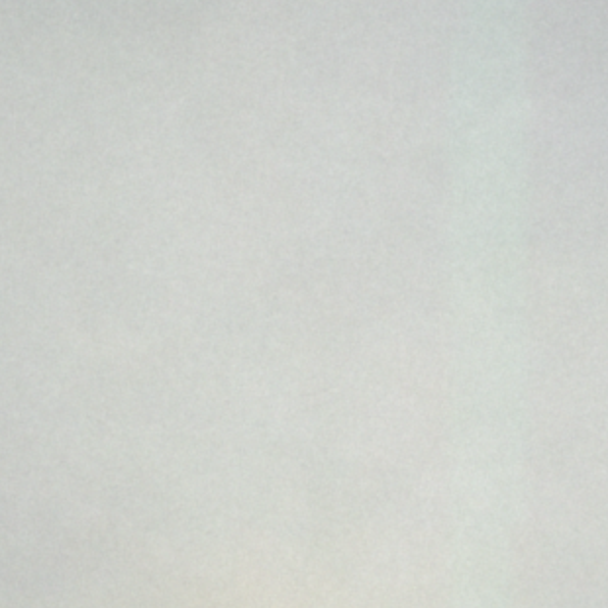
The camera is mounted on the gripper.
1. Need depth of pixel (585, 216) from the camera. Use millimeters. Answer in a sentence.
Pixel (585, 216) has a depth from the camera of 106 mm.
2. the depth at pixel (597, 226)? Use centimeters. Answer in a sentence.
Pixel (597, 226) sits 10.6 cm from the camera.
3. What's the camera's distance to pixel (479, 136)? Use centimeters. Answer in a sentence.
Looking through the camera, pixel (479, 136) is about 10.5 cm away.
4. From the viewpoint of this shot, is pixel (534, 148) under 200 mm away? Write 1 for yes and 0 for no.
1
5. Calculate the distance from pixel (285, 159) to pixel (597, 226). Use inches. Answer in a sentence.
distance from pixel (285, 159) to pixel (597, 226) is roughly 1.8 in
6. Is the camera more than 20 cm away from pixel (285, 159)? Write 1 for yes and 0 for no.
0
